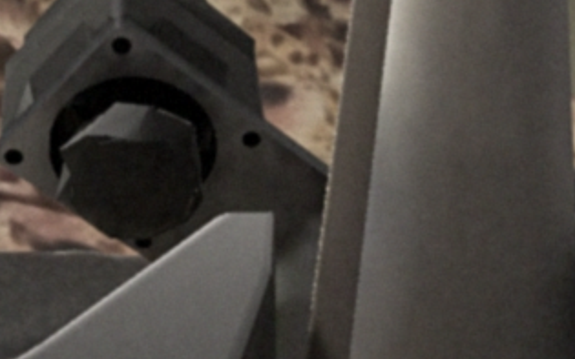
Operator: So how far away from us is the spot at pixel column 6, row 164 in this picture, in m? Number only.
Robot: 0.196
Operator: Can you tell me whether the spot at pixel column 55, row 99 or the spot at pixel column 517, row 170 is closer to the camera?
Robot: spot at pixel column 517, row 170
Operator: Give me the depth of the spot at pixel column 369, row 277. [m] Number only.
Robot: 0.073
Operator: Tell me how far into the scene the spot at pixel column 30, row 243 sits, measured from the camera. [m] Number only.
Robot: 1.630
